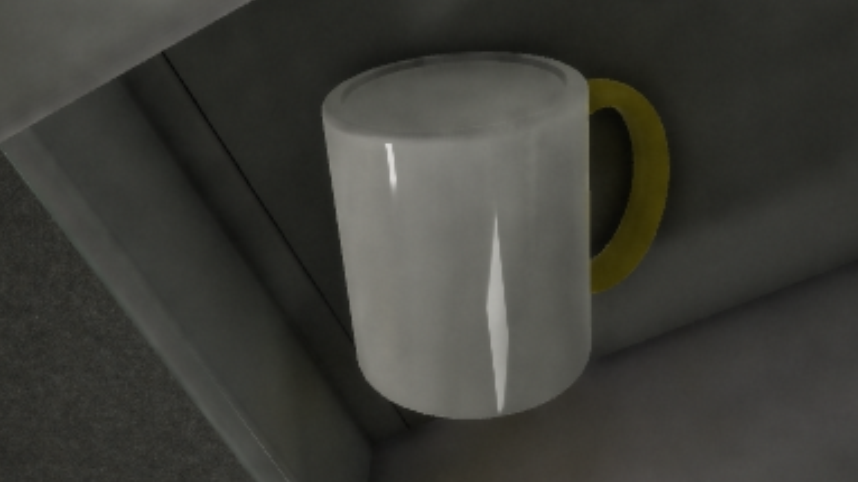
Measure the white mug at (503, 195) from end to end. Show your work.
Physical span: about 11.9 cm
Opposite edges: (483, 51), (534, 407)
Span in the image = sqrt((534 - 483)^2 + (407 - 51)^2) = 360 px
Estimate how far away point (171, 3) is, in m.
0.094
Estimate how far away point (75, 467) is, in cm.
134.5
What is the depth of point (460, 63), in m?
0.288
